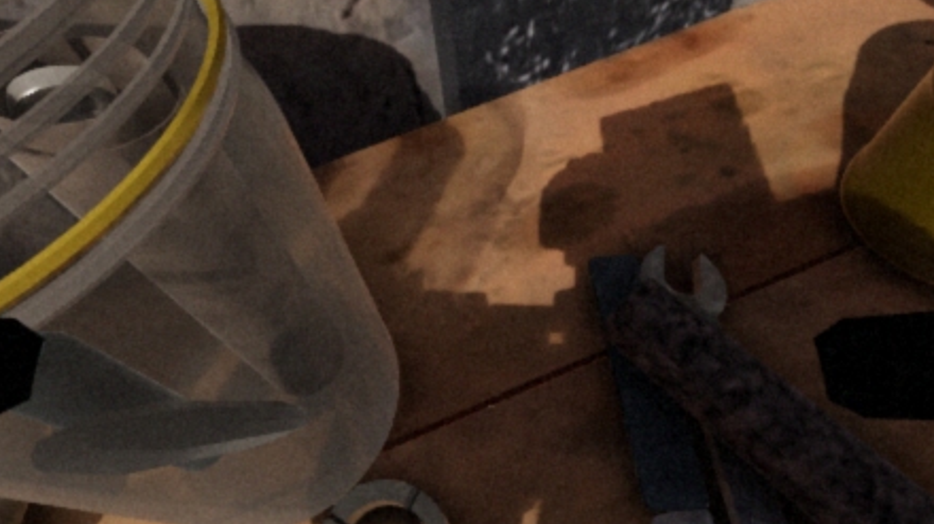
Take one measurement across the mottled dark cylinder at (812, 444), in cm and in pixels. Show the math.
Actual size ≈ 2.3 cm
Opposite edges: (776, 489), (833, 419)
Size in the image = √((833 − 776)² + (489 − 419)²) = 90 px
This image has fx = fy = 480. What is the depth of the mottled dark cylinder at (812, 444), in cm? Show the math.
Distance = focal length × actual size ÷ size in the image = 480 × 2.3 ÷ 90 = 12.3 cm
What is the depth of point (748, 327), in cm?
16.7
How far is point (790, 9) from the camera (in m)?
0.247
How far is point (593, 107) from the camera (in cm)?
23.1
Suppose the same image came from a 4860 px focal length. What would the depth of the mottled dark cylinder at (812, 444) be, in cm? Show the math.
Distance = focal length × actual size ÷ size in the image = 4860 × 2.3 ÷ 90 = 124.2 cm
